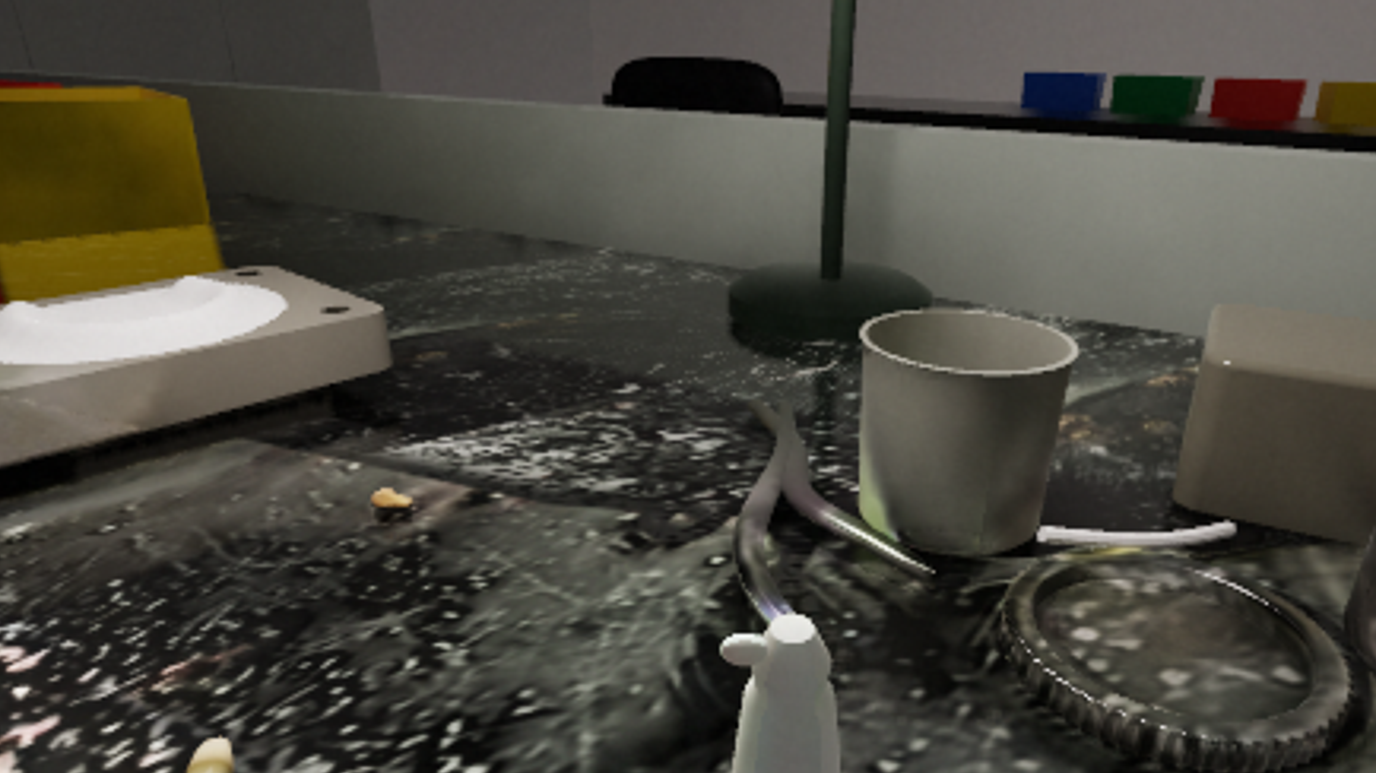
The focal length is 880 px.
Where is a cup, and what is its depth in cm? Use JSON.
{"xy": [978, 464], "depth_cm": 23.2}
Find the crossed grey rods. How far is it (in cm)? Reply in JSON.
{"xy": [749, 555], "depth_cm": 22.4}
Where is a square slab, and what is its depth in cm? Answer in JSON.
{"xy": [293, 340], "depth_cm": 31.2}
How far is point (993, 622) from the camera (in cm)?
22.0
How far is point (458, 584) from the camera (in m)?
0.230
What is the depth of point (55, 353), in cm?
28.1
